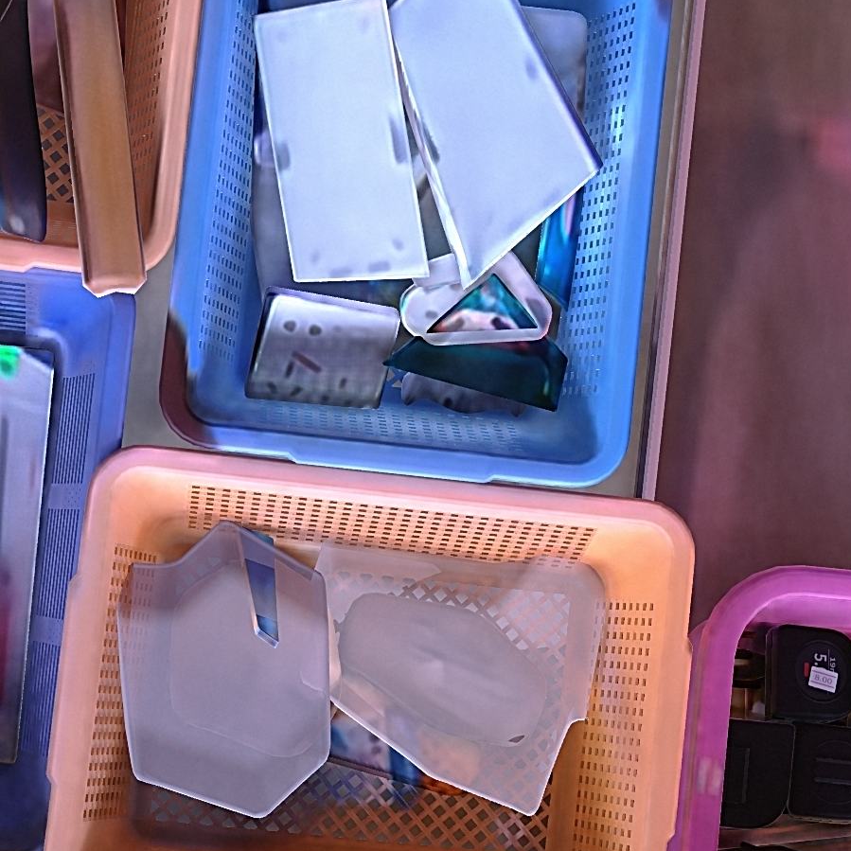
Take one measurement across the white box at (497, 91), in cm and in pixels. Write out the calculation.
True span ~ 9.7 cm
Edges: (414, 135), (551, 64)
Apparent span = sqrt((551 - 414)**2 + (135 - 64)**2) = 154 px
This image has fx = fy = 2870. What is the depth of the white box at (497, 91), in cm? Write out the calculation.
Distance from the camera = focal length * true span / apparent span = 2870 * 9.7 / 154 = 180.8 cm
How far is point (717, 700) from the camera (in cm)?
186.9
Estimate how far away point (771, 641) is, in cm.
215.4
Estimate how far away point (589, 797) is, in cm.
182.5
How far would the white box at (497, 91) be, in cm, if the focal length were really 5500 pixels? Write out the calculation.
Distance from the camera = focal length * true span / apparent span = 5500 * 9.7 / 154 = 346.4 cm
